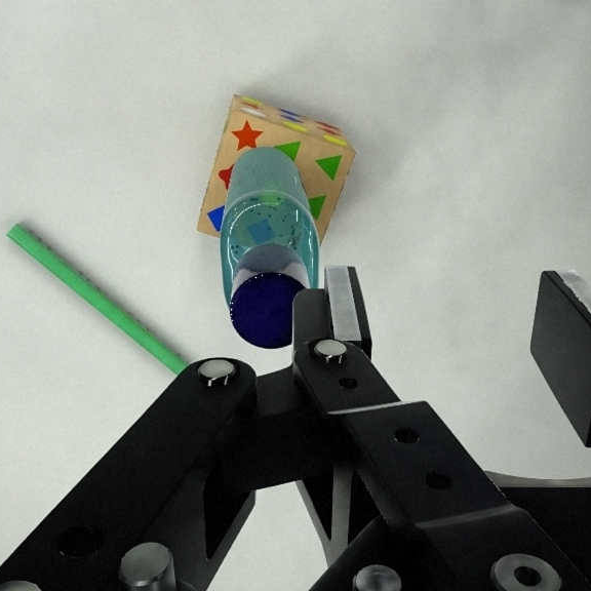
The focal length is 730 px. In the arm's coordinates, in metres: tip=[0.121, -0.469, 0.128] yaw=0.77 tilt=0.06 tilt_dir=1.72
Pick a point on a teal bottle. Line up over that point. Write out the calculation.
Teal bottle: pixel (259, 191)
Where the gripper would land: (347, 148)
Gap right in the picture ≈ -0.041 m
Gap up in the picture ≈ 0.012 m (measured in the arm's xy plane; from this camera angle, the point appears below the landing spot)
Picture right, in the arm's axes = (cos(yaw), sin(yaw)) = (cos(0.77), sin(0.77)) = (0.718, 0.696)
Picture up, in the arm's axes = (-sin(yaw), cos(yaw)) = (-0.696, 0.718)
Move = gap right * picture right + gap up * picture up = -0.041 * (0.718, 0.696) + 0.012 * (-0.696, 0.718) = (-0.038, -0.020) m
New position = tip + move = (0.121, -0.469) + (-0.038, -0.020) = (0.083, -0.489) m
Length of the move = sqrt((-0.038)^2 + (-0.020)^2) = 0.043 m
Already lined up (within 0.02 m)? 0.043 >= 0.02, so no
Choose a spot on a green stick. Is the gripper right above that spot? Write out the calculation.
Green stick: pixel (74, 276)
Where the gripper would land: (347, 148)
Gap right in the picture ≈ -0.134 m
Gap up in the picture ≈ -0.064 m
Picture right, in the arm's axes = (cos(yaw), sin(yaw)) = (cos(0.77), sin(0.77)) = (0.718, 0.696)
Picture up, in the arm's axes = (-sin(yaw), cos(yaw)) = (-0.696, 0.718)
Move = gap right * picture right + gap up * picture up = -0.134 * (0.718, 0.696) + (-0.064) * (-0.696, 0.718) = (-0.052, -0.139) m
New position = tip + move = (0.121, -0.469) + (-0.052, -0.139) = (0.069, -0.608) m
Length of the move = sqrt((-0.052)^2 + (-0.139)^2) = 0.148 m
Lined up (within 0.02 m)? 0.148 >= 0.02, so no
